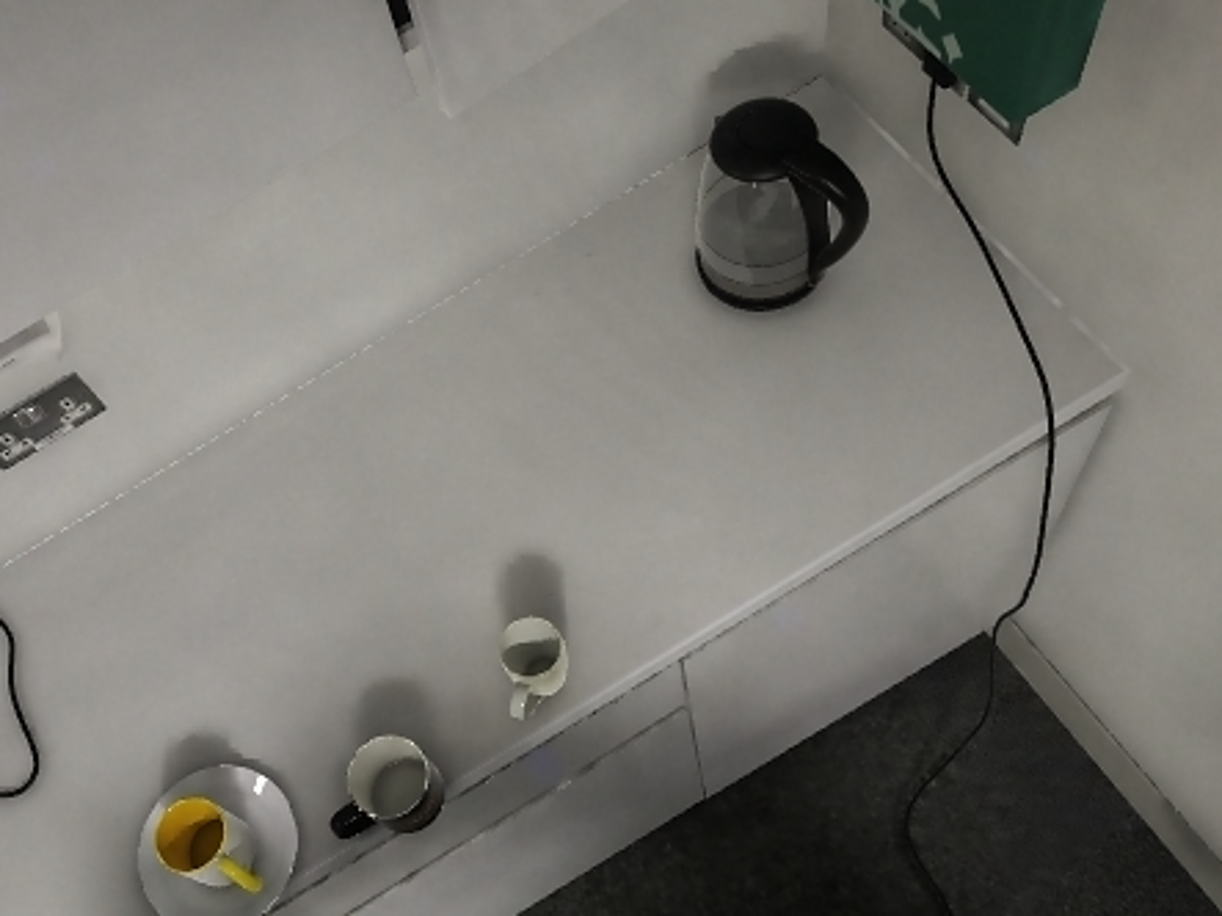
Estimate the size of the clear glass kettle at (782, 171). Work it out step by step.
Actual size ≈ 23.4 cm
Edges: (782, 100), (782, 294)
Size in pixels = 294 - 100 = 194 px
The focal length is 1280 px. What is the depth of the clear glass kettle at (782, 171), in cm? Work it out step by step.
Distance = focal length × actual size / size in pixels = 1280 × 23.4 / 194 = 154.4 cm
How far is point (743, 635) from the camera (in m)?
1.526
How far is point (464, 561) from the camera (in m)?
1.536
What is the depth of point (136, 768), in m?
1.520
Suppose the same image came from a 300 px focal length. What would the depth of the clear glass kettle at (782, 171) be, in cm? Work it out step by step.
Distance = focal length × actual size / size in pixels = 300 × 23.4 / 194 = 36.2 cm
